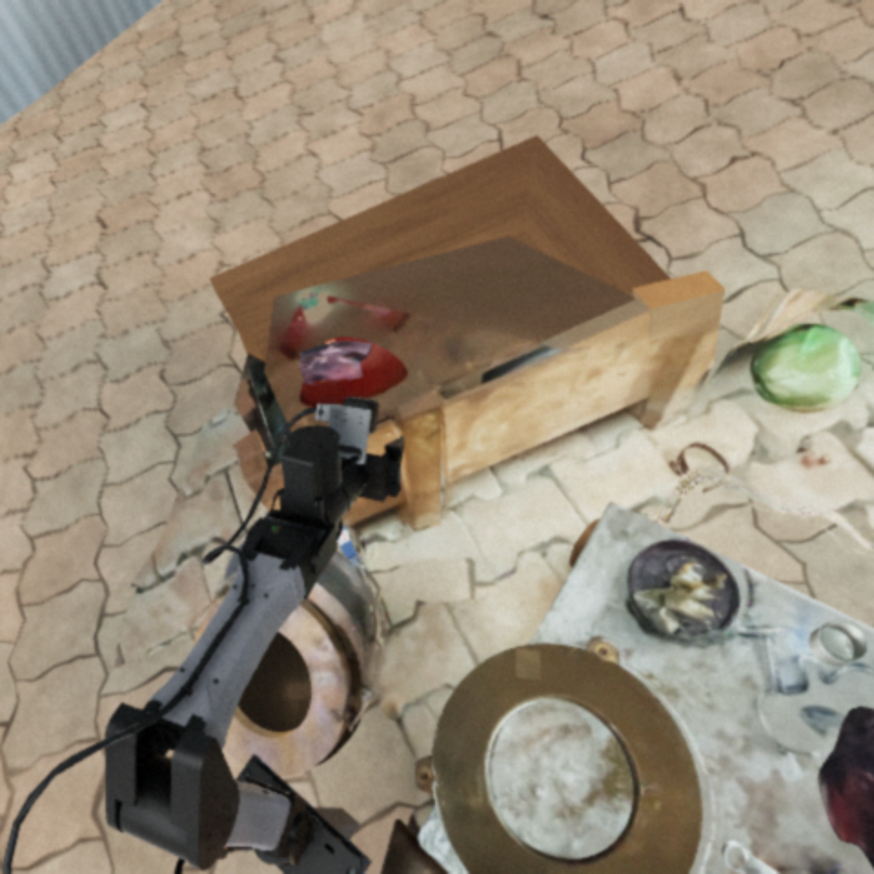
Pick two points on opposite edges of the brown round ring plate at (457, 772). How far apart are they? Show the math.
Physical size ≈ 32.5 cm
Edges: (428, 756), (691, 756)
Size in pixels = 691 - 428 = 263 px
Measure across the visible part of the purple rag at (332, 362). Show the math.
Physical size ≈ 12.0 cm
Edges: (299, 368), (367, 356)
Size in pixels = sqrt((367 - 299)^2 + (368 - 356)^2) = 69 px
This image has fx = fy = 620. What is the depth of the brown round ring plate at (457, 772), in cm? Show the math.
Depth = focal length * physical size / size in pixels = 620 * 32.5 / 263 = 76.6 cm
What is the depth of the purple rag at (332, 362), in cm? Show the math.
Depth = focal length * physical size / size in pixels = 620 * 12.0 / 69 = 107.8 cm
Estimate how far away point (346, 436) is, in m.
0.751
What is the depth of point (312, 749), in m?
1.101
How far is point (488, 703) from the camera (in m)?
0.846
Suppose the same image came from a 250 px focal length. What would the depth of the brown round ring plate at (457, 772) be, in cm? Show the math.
Depth = focal length * physical size / size in pixels = 250 * 32.5 / 263 = 30.9 cm
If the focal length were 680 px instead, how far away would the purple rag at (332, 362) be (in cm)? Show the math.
Depth = focal length * physical size / size in pixels = 680 * 12.0 / 69 = 118.3 cm
